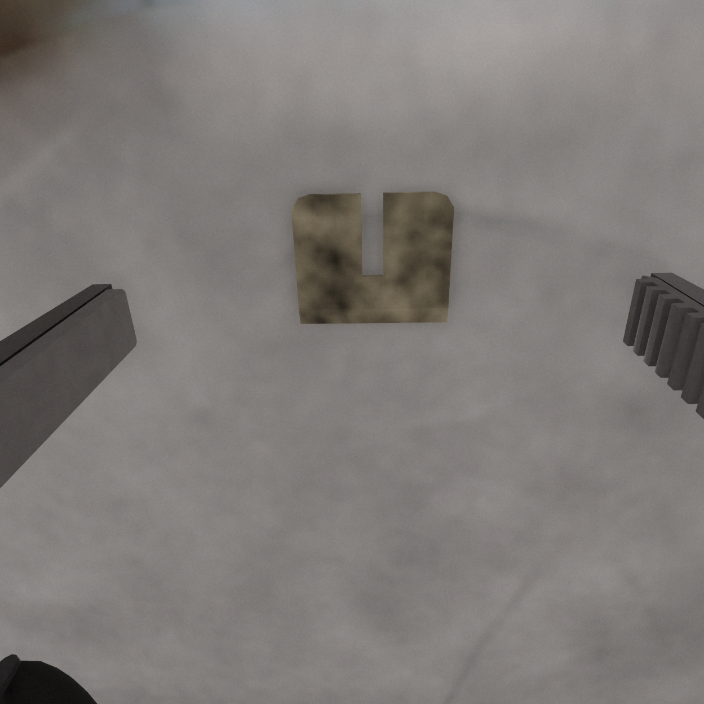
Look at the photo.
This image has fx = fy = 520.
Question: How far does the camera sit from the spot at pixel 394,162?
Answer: 138 mm

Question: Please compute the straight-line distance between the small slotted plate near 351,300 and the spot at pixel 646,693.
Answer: 226 mm

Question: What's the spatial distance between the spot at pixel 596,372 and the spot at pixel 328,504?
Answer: 102 mm

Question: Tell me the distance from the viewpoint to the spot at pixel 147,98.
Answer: 134 mm

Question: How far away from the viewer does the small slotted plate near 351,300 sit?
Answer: 153 mm

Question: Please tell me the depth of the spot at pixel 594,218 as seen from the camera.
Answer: 142 mm

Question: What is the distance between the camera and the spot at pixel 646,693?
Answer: 232 mm

